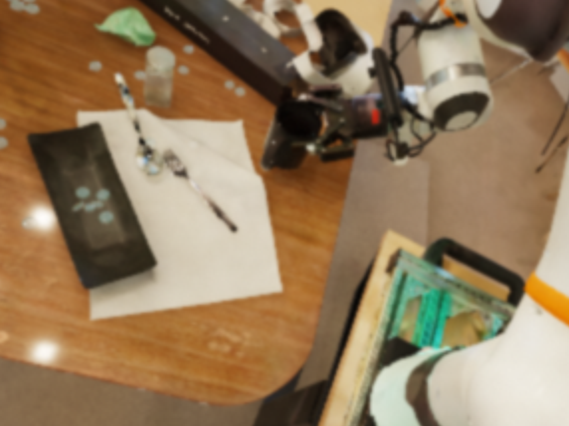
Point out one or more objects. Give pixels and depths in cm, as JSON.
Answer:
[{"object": "black tray", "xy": [68, 164], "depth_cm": 78.5}, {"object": "black mug", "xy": [283, 132], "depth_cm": 77.0}, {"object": "white placemat", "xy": [225, 267], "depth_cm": 78.3}]

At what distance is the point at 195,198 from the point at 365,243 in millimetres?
1083

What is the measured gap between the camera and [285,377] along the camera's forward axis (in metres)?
0.730

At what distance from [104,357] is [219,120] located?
0.451 m

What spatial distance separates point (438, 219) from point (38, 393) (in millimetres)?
1511

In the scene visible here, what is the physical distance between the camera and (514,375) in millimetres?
311

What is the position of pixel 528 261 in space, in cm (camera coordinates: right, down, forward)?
(113.0, 22.7, 195.8)

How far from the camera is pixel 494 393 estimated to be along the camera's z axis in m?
0.317

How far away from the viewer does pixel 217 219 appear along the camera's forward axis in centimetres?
81.7

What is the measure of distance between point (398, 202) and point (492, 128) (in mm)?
798

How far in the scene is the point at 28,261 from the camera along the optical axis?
0.722 metres

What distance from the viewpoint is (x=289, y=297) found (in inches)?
31.04

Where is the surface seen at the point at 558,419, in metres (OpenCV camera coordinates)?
(0.188, 0.141, 0.284)

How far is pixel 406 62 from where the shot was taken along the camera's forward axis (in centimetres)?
231.9

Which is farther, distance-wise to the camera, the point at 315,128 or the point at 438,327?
the point at 315,128

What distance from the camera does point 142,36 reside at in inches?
36.19

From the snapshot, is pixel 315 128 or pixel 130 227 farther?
pixel 315 128
